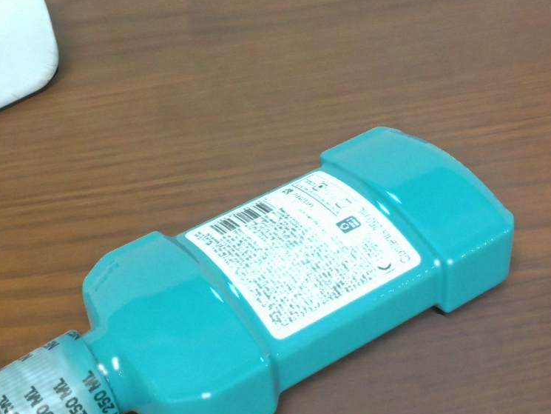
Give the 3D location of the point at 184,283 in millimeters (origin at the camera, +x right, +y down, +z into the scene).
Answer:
(-28, 23, 299)

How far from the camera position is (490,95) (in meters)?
0.43

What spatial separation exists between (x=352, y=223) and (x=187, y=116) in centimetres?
13.8

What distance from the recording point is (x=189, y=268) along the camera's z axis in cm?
30.4

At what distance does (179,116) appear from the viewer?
0.43 metres

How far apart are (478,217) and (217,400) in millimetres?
107

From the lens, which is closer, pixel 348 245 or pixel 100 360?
pixel 100 360

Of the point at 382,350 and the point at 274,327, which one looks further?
the point at 382,350

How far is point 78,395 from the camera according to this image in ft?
0.91

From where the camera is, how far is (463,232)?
31.4 cm

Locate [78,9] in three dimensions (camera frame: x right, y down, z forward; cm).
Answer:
(-10.6, -10.5, 51.4)

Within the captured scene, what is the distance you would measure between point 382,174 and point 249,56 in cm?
15.5

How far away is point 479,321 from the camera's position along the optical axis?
0.33m

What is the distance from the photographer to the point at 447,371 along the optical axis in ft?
1.02

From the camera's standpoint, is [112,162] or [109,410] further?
[112,162]

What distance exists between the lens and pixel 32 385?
0.909ft

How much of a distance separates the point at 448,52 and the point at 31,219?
0.21 m

